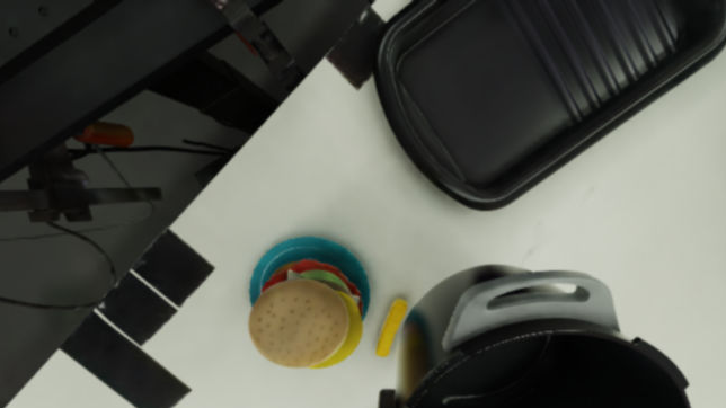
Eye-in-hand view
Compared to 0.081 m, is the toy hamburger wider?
Nope.
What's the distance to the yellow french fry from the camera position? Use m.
0.275 m.
